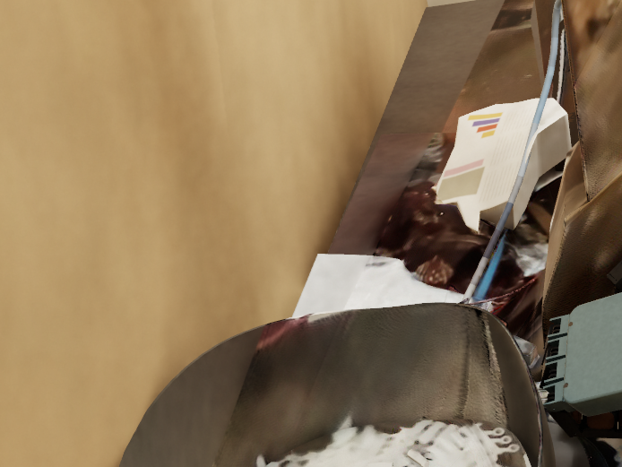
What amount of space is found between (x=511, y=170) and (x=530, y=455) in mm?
378

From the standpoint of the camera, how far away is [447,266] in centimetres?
127.0

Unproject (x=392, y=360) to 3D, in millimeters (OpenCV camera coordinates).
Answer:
(84, 131, 1067)

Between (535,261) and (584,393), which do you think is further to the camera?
(535,261)

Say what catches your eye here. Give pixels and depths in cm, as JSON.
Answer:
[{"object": "hose", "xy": [507, 210], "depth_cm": 121.1}, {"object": "dark basin", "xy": [220, 393], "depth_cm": 104.4}]

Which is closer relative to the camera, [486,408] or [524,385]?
[524,385]

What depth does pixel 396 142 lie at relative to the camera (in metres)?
1.63

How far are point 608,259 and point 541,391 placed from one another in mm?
171

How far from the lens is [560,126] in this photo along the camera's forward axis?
128.0cm

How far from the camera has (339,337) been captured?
1.06 m

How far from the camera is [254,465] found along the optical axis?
1080mm

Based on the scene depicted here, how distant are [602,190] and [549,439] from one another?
0.27m

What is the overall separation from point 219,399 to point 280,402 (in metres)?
0.07

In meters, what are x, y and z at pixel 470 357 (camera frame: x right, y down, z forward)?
(0.161, 0.125, 1.041)

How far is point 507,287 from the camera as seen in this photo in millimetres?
1250

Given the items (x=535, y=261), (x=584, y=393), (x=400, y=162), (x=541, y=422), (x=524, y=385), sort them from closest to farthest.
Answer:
(x=541, y=422), (x=584, y=393), (x=524, y=385), (x=535, y=261), (x=400, y=162)

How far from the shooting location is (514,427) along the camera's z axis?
40.67 inches

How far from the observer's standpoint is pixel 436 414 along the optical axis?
1083 mm
